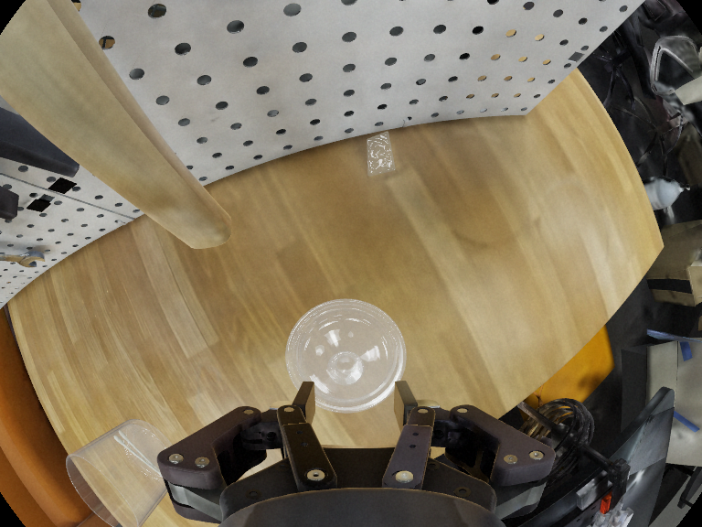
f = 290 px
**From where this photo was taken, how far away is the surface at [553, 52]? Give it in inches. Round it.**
5in

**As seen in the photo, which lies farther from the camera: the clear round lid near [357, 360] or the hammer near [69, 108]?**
The clear round lid

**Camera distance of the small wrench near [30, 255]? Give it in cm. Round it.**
15cm

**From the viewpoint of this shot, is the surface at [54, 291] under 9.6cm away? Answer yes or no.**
No

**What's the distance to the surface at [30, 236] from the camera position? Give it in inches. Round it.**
6in

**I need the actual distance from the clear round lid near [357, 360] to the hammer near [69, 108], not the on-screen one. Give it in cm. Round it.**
20cm

